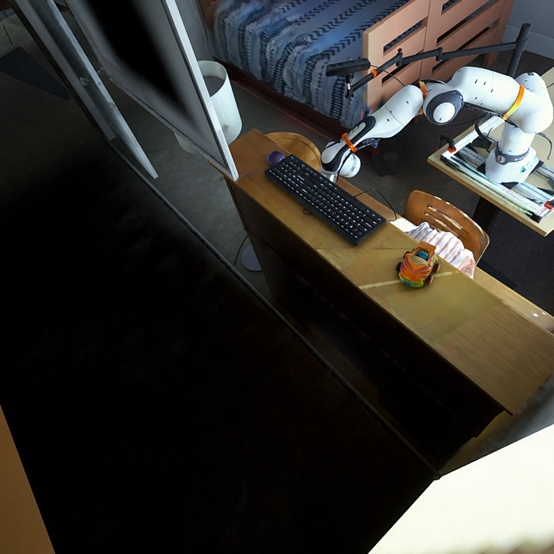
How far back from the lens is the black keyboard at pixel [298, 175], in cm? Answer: 133
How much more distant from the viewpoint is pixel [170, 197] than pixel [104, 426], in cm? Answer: 88
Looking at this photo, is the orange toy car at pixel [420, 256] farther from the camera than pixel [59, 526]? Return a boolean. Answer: false
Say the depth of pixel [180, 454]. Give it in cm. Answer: 206
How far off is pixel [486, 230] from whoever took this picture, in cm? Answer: 195
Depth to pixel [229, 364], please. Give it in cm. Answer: 227
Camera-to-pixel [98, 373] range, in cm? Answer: 240
